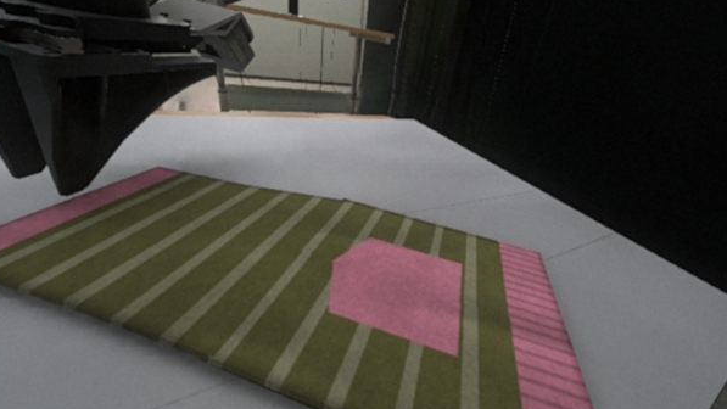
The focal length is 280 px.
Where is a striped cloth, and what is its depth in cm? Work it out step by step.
Position in the image: (272, 307)
Edge pixels: (8, 221), (584, 381)
Apparent span = √((584 - 8)² + (381 - 221)²) = 598 px
True span ≈ 31.9 cm
Distance = focal length · true span / apparent span = 280 · 31.9 / 598 = 14.9 cm
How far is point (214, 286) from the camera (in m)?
0.14
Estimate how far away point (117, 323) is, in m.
0.12
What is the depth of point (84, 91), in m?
0.16
